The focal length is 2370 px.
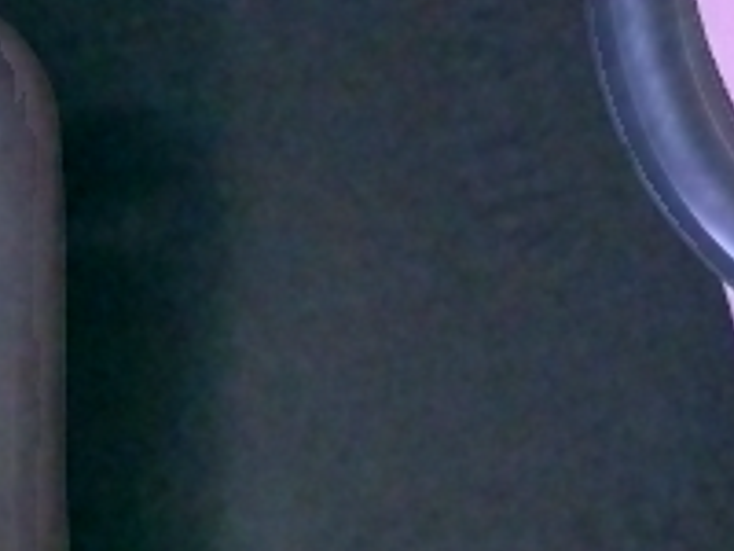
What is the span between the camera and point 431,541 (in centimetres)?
21.4

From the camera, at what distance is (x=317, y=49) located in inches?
8.13

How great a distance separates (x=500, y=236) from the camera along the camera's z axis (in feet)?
0.682

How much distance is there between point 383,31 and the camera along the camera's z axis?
0.206 meters

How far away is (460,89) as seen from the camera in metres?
0.206

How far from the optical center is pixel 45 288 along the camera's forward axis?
0.600ft

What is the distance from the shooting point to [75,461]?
215mm

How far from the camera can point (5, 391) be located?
0.183 m

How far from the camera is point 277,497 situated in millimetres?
214
